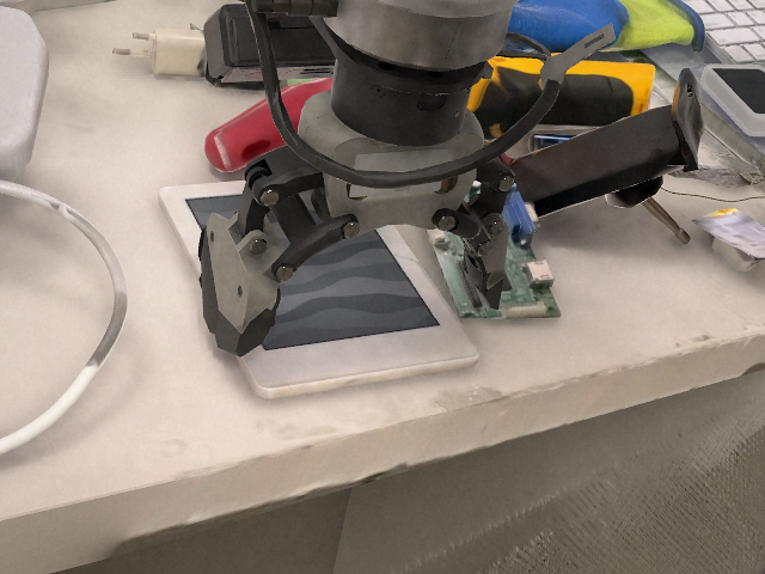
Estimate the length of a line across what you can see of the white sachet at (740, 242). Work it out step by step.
Real span ≈ 2.9 cm
Opposite edges: (726, 262), (757, 221)
Span in the image = √((757 - 726)² + (262 - 221)²) = 51 px
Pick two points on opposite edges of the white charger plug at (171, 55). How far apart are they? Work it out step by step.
Real span ≈ 2.8 cm
Opposite edges: (167, 28), (174, 76)
Span in the image = √((174 - 167)² + (76 - 28)²) = 49 px
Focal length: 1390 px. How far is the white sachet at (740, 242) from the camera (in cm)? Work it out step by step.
Depth = focal length · real span / span in the image = 1390 · 2.9 / 51 = 79.0 cm
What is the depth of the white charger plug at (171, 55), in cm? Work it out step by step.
Depth = focal length · real span / span in the image = 1390 · 2.8 / 49 = 79.4 cm
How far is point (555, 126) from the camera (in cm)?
83.2
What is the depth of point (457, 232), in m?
0.609
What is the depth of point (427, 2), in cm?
51.5
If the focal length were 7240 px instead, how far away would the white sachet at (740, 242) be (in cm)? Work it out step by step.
Depth = focal length · real span / span in the image = 7240 · 2.9 / 51 = 411.7 cm
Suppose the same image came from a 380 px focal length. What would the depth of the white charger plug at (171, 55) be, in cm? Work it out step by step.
Depth = focal length · real span / span in the image = 380 · 2.8 / 49 = 21.7 cm
